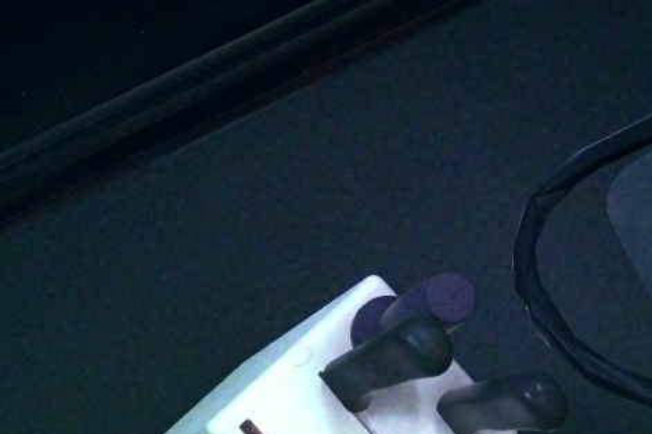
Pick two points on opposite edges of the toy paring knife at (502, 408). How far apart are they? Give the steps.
Real size ~ 1.5 cm
Edges: (498, 378), (506, 431)
Apparent size = sqrt((506 - 498)**2 + (431 - 378)**2) = 54 px
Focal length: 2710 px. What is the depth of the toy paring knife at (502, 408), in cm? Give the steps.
Depth = focal length * real size / apparent size = 2710 * 1.5 / 54 = 75.3 cm
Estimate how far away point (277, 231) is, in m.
0.978
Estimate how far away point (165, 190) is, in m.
0.993
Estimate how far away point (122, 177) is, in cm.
99.9
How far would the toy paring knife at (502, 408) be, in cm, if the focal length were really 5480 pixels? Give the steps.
Depth = focal length * real size / apparent size = 5480 * 1.5 / 54 = 152.2 cm
